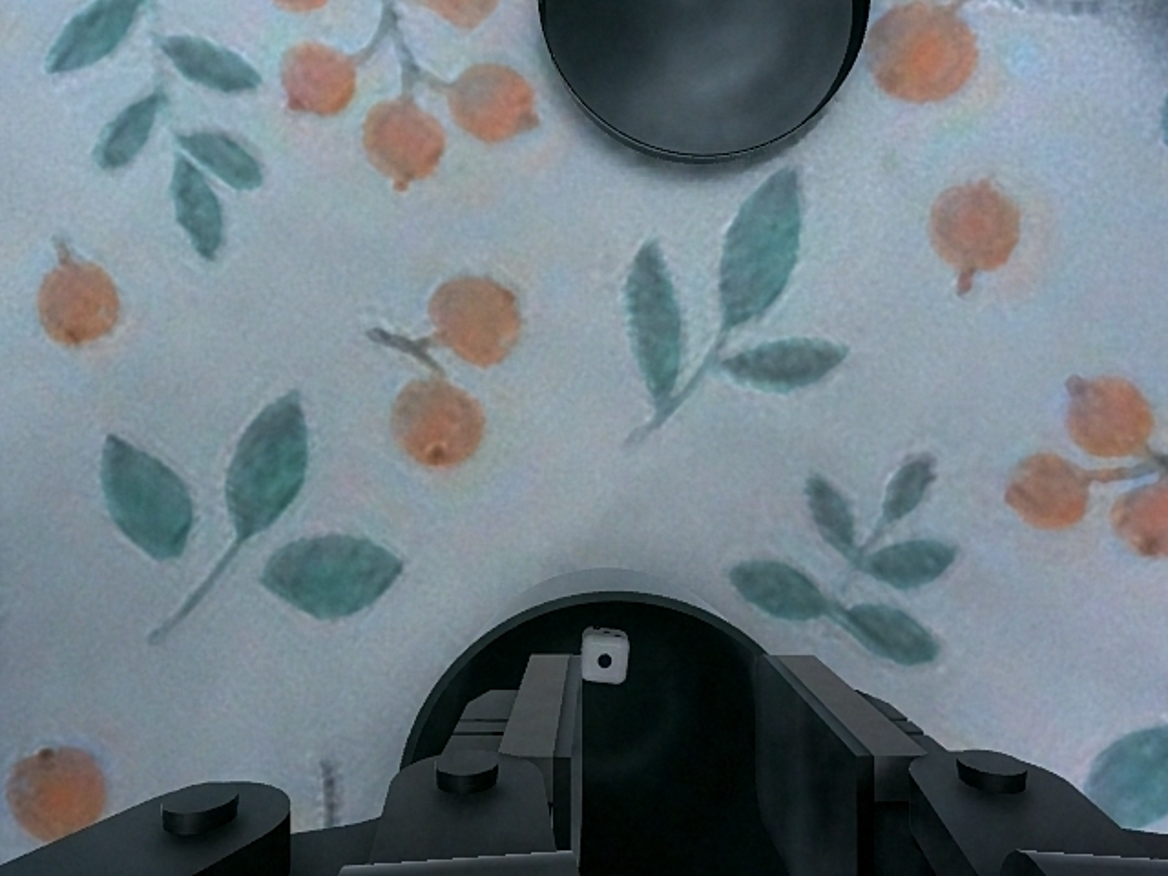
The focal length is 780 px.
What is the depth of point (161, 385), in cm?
20.8
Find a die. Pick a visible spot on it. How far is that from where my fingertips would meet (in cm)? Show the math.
Where the fingertips would meet: at (674, 747), depth: about 9.9 cm
Die: at (604, 643), depth: about 19.3 cm
Forward = object depth - fingertip depth = 19.3 - 9.9 = 9.4 cm
Right of the fingertips: about -0.6 cm
Down from the fingertips: about 1.1 cm
Distance = sqrt(forward^2 + right^2 + down^2) = sqrt(9.4^2 + (-0.6)^2 + 1.1^2) = 9.5 cm
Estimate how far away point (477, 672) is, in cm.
18.8
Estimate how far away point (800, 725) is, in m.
0.086
